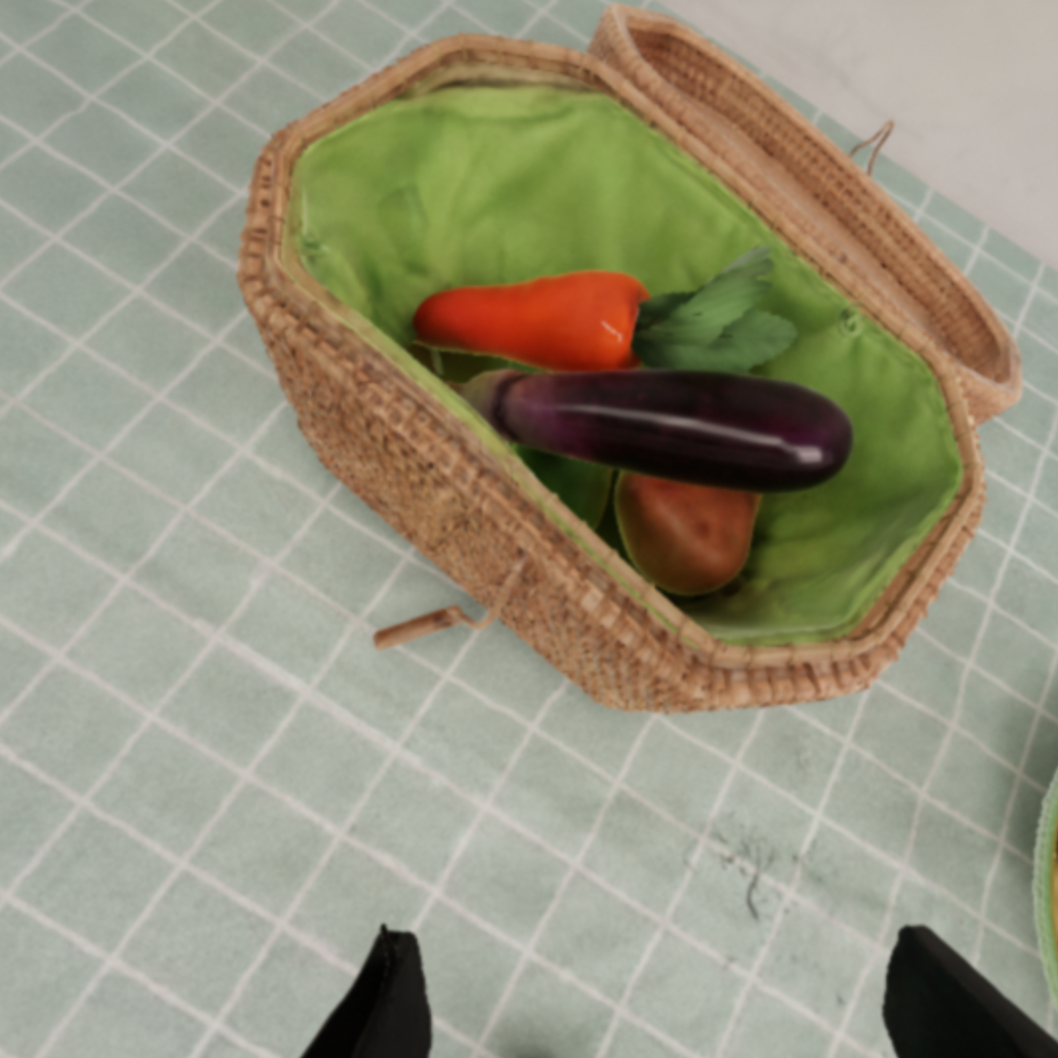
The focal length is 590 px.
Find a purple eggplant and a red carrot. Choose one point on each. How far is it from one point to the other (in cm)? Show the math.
Purple eggplant: pixel (781, 426), depth ≈ 20.6 cm
Red carrot: pixel (585, 310), depth ≈ 22.3 cm
Offset across the image ≈ 8.3 cm
Depth offset = 22.3 − 20.6 = 1.7 cm
Straight-line distance = √(offset across the image² + depth offset²) = √(8.3² + 1.7²) = 8.5 cm
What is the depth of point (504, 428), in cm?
23.7
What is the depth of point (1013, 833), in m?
0.305
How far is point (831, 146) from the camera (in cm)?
35.2
